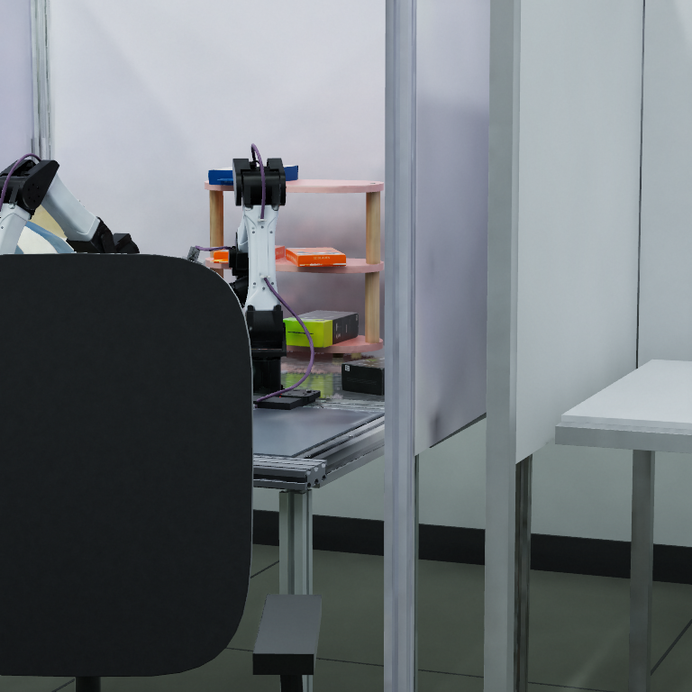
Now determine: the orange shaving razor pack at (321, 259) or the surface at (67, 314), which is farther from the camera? orange shaving razor pack at (321, 259)
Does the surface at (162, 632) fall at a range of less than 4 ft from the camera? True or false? false
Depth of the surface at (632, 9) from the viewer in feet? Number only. 12.9
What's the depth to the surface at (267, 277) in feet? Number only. 11.7
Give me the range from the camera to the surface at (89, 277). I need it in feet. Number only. 8.6
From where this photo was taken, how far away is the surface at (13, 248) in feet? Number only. 12.6
